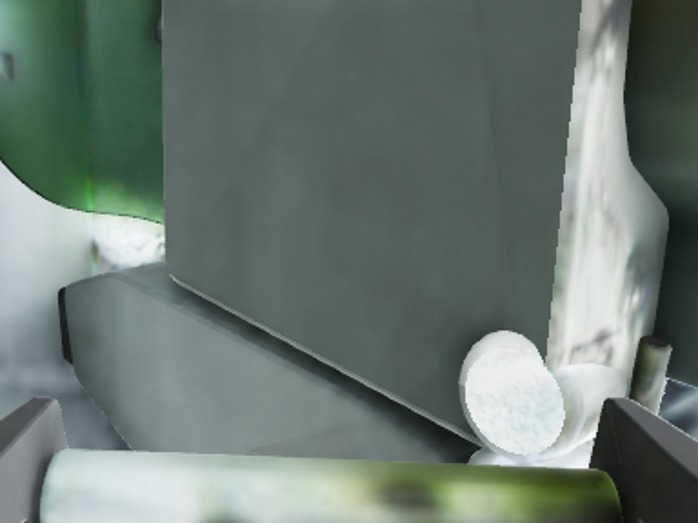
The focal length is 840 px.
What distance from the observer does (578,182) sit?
139 millimetres

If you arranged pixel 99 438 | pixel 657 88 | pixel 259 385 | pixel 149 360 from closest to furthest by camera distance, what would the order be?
1. pixel 657 88
2. pixel 259 385
3. pixel 149 360
4. pixel 99 438

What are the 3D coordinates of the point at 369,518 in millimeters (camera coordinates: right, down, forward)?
(2, 29, 94)

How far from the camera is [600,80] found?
0.14 meters

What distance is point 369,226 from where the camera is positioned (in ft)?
0.60

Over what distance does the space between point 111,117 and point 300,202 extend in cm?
17.4

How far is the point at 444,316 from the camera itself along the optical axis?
6.64 inches

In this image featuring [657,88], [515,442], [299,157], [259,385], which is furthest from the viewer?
[259,385]

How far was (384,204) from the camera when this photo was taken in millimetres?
178

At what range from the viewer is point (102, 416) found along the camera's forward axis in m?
0.35

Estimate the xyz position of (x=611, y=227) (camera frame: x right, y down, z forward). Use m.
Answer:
(0.045, -0.006, 0.147)

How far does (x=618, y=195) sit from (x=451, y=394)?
5.2 cm

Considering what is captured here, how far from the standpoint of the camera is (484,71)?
0.496ft

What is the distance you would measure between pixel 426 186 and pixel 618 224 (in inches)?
1.49

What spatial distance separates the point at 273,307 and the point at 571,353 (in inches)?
3.66

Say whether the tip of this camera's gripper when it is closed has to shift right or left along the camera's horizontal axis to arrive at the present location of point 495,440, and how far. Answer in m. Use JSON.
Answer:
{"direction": "right", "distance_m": 0.030}

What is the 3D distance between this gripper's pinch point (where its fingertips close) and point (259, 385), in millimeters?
129

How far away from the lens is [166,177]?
258 mm

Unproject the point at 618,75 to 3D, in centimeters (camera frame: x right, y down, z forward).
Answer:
(4.4, -3.0, 13.8)

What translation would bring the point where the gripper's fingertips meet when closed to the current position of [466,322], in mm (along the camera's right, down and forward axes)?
(25, -10, 58)

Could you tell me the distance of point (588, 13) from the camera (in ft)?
0.43

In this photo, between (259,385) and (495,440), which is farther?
(259,385)

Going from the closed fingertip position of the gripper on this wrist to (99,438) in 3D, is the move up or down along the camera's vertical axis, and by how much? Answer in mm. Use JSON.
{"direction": "down", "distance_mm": 49}

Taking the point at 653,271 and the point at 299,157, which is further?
the point at 299,157

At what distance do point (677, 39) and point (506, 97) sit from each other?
0.095ft

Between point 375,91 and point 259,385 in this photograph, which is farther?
point 259,385

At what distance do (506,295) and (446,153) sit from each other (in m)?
0.03
